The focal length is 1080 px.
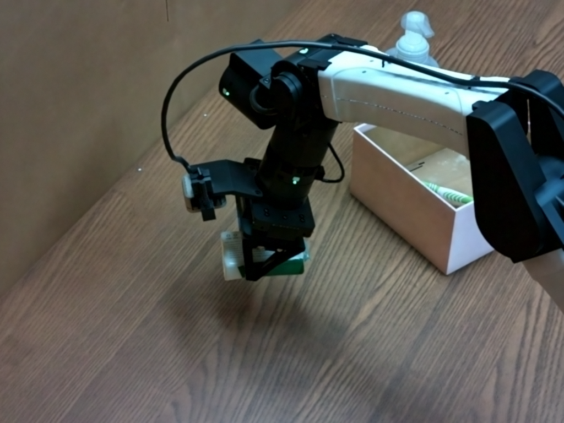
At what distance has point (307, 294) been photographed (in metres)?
1.239

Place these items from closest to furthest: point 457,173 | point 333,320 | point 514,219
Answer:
point 514,219, point 333,320, point 457,173

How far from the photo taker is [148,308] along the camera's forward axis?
1.221 meters

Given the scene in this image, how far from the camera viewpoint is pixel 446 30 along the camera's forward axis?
1.659 metres

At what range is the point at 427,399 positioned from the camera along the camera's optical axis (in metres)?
1.127

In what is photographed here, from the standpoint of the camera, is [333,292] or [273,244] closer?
[273,244]

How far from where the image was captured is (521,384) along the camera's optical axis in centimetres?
114.3

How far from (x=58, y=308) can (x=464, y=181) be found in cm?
53.5

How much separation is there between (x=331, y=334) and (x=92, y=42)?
1.422ft

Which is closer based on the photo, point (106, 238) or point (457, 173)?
point (106, 238)

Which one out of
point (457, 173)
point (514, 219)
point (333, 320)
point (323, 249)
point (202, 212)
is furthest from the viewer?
point (457, 173)

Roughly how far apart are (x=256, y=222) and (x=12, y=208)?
304 mm

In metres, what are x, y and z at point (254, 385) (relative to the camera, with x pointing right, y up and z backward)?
(-0.029, -0.184, -1.140)

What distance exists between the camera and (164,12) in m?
1.369

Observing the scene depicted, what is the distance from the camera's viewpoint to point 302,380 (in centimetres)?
114.6

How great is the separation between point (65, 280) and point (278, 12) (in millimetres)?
613

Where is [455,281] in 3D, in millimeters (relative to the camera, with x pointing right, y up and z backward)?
(202, -82, -1256)

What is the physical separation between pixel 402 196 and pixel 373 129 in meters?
0.102

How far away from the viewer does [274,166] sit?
107.1cm

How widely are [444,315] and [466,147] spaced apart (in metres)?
0.388

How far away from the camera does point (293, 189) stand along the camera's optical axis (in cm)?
108.0

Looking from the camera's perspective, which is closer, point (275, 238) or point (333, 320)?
point (275, 238)

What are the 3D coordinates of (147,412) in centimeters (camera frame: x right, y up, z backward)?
(-13.8, -20.7, -111.2)
